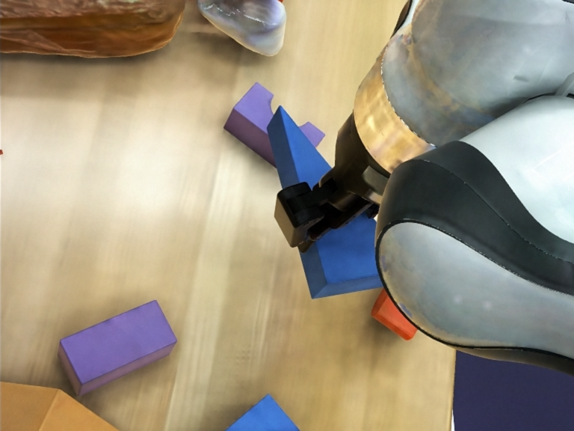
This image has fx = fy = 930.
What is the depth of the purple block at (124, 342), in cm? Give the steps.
Actual size ≈ 7.9 cm
Edges: (65, 370), (168, 323)
Size in pixels = √((168 − 65)² + (370 − 323)²) = 113 px
Distance from the camera = focal length × actual size / size in pixels = 930 × 7.9 / 113 = 65.0 cm
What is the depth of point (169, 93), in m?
0.813
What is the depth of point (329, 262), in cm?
68.4
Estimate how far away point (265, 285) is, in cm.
77.4
